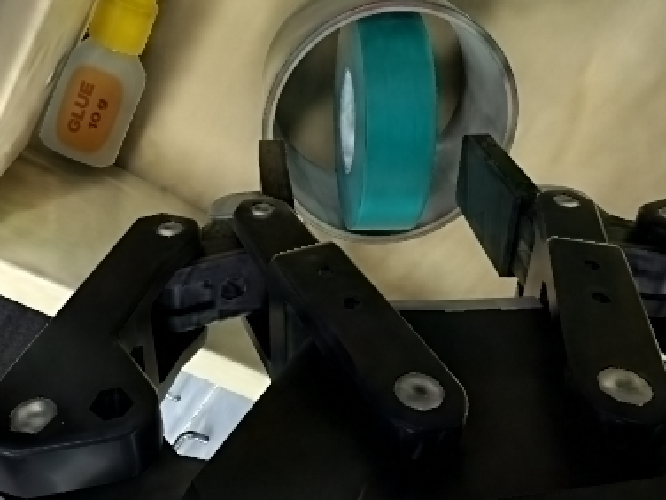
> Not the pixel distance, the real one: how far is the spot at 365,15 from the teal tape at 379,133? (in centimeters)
3.6 centimetres
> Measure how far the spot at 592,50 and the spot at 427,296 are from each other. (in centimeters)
12.4 centimetres
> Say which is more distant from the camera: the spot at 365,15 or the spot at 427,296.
The spot at 427,296
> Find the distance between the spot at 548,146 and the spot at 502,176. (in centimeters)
12.5 centimetres
